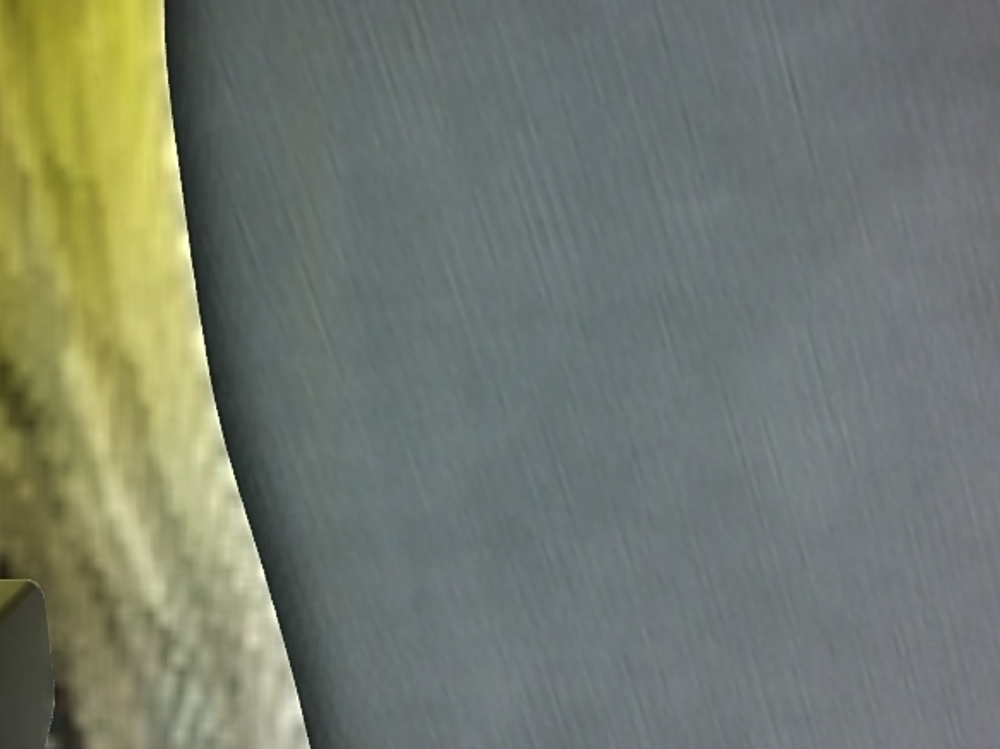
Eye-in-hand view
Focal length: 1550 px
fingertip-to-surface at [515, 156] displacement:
0.5 centimeters left; 2.7 centimeters up; 4.4 centimeters forward
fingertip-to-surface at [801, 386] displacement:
2.3 centimeters right; 0.4 centimeters up; 4.4 centimeters forward
